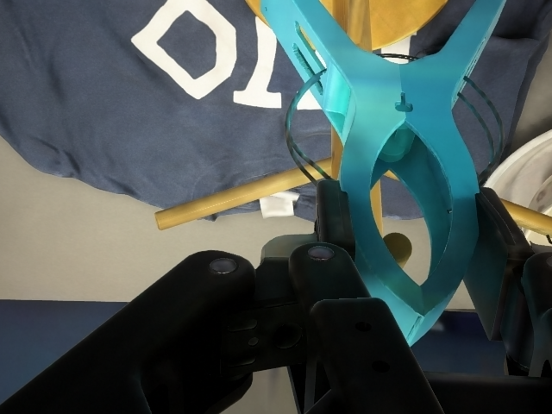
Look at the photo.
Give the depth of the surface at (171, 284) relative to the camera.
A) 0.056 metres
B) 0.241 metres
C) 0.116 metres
C
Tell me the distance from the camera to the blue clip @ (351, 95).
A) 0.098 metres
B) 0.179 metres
B
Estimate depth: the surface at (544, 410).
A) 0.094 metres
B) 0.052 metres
A
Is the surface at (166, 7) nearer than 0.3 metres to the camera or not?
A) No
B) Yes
A
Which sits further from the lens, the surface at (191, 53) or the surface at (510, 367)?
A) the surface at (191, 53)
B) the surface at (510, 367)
A
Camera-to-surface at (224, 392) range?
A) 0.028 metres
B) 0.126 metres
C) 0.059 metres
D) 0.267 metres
B
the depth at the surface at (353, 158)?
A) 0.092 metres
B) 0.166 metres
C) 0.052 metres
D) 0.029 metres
B
